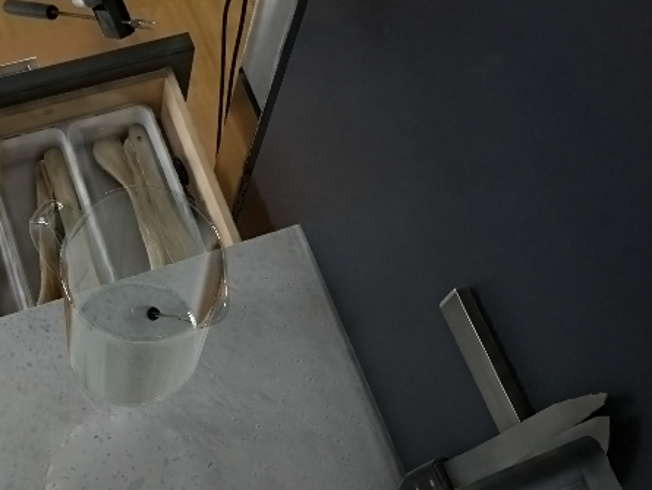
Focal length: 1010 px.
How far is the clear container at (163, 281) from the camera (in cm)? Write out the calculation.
True span ≈ 12.4 cm
Edges: (64, 313), (228, 261)
Span in the image = sqrt((228 - 64)^2 + (313 - 261)^2) = 172 px
Depth = focal length * true span / span in the image = 1010 * 12.4 / 172 = 72.8 cm
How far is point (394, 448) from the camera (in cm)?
87.4
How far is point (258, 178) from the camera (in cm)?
105.1
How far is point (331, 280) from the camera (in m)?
0.916
